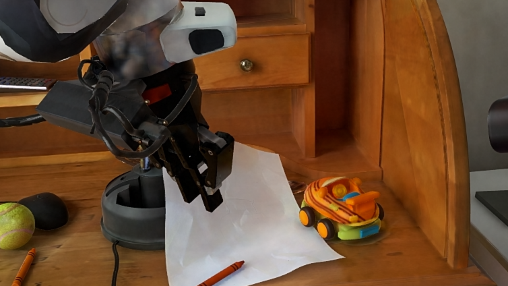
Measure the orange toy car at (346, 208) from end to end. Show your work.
True size ≈ 11.3 cm
Edge pixels: (301, 208), (382, 208)
Size in the image = 382 - 301 = 81 px
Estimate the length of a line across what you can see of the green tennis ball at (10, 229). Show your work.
True size ≈ 6.1 cm
Edge pixels: (10, 203), (10, 249)
Size in the image = 249 - 203 = 46 px
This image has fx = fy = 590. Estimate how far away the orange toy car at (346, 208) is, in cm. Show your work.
Distance = focal length * true size / size in the image = 590 * 11.3 / 81 = 82.3 cm
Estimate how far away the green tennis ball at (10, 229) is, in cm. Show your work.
Distance = focal length * true size / size in the image = 590 * 6.1 / 46 = 78.2 cm
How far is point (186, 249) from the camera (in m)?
0.750
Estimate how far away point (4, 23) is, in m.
0.415
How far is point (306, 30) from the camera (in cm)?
95.6
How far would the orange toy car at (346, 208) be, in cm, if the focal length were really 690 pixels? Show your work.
Distance = focal length * true size / size in the image = 690 * 11.3 / 81 = 96.3 cm
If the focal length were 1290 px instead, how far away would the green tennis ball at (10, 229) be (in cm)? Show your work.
Distance = focal length * true size / size in the image = 1290 * 6.1 / 46 = 171.1 cm
